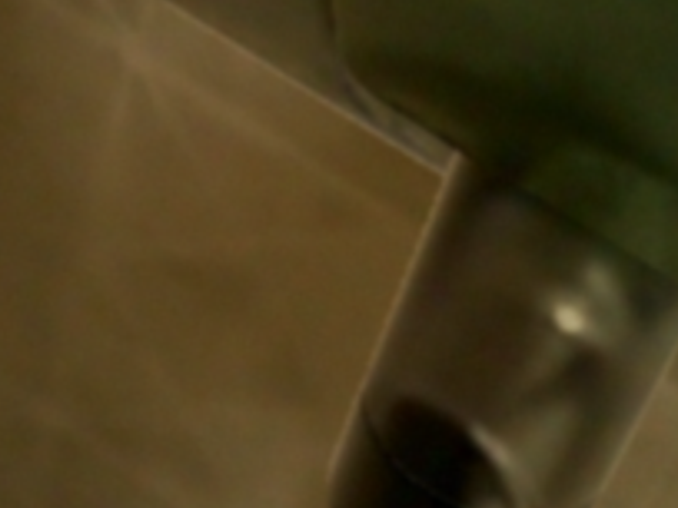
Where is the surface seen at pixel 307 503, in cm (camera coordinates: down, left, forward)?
(6.4, 0.8, 54.2)

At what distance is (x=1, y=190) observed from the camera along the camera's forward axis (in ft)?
1.725

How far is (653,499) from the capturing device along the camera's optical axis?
1.539ft

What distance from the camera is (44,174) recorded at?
20.15 inches

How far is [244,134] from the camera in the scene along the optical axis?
0.463m

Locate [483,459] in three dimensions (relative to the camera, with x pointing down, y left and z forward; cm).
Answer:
(3.2, -2.3, 32.7)

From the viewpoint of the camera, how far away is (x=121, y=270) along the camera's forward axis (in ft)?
1.708

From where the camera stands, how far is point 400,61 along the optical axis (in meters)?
0.293

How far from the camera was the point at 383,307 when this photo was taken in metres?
0.476

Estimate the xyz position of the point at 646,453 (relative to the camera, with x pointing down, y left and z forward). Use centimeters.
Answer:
(4.4, -6.8, 46.0)

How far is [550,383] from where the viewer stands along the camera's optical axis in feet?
1.033

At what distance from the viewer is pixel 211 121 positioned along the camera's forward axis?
0.466m
